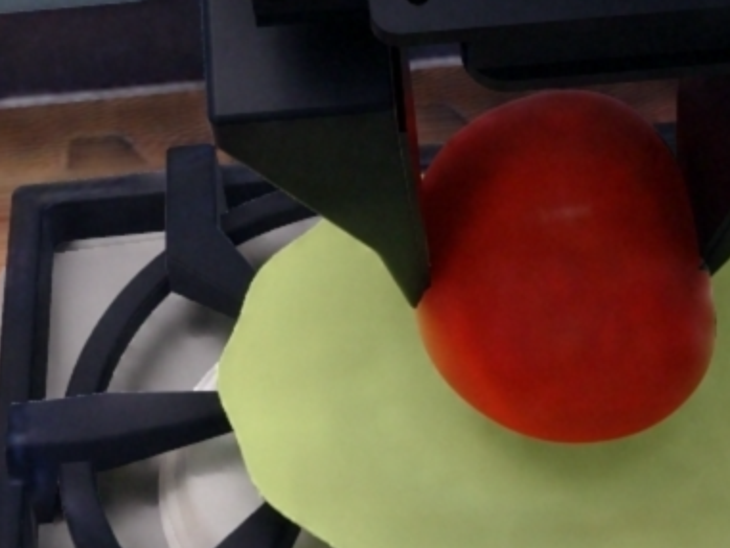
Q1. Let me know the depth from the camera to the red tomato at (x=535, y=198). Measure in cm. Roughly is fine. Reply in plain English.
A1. Maybe 26 centimetres.

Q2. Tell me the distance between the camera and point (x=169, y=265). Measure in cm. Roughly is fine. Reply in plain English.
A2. Depth: 32 centimetres.

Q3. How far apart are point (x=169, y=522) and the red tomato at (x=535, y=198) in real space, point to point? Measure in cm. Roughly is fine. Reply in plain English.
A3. Estimated: 9 centimetres.

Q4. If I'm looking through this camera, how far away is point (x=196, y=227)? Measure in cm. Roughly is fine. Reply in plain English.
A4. It's roughly 33 centimetres from the lens.

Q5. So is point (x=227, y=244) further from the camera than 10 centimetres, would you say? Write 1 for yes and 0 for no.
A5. 1

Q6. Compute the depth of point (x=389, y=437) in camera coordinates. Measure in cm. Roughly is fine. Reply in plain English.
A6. Somewhere near 28 centimetres.

